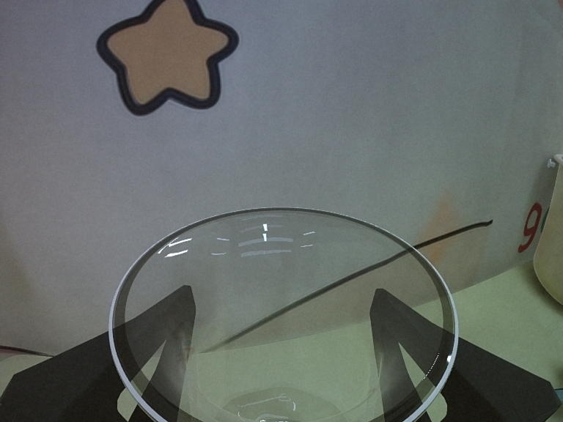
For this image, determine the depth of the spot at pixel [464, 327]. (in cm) About 25.6 centimetres from the camera.
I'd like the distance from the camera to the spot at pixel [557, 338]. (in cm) 21.2 centimetres.
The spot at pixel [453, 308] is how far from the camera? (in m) Roughly 0.061 metres from the viewpoint.
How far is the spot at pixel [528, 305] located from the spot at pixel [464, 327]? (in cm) approx 12.4 centimetres
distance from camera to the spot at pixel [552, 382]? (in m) Approximately 0.165 metres.
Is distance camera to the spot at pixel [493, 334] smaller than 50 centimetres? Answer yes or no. yes
